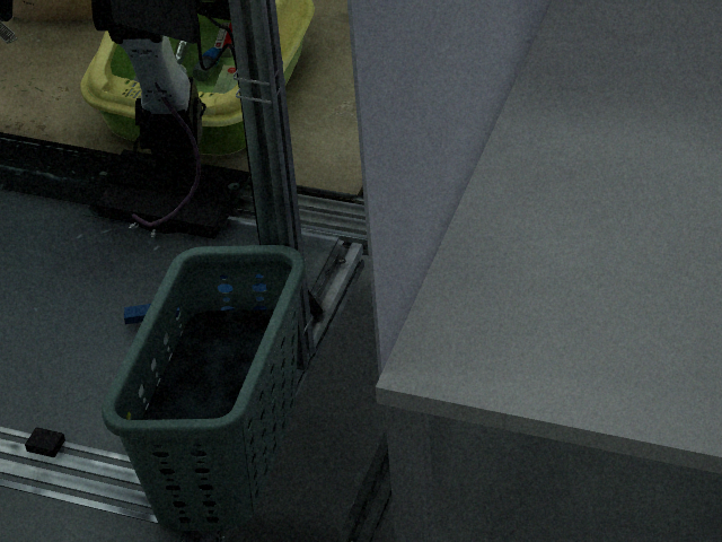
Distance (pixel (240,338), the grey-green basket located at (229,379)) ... 0.07m
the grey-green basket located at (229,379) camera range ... 2.21m
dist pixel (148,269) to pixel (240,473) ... 0.51m
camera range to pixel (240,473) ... 2.14m
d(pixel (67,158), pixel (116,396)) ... 0.76m
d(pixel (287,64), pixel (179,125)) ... 0.25m
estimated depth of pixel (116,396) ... 2.09m
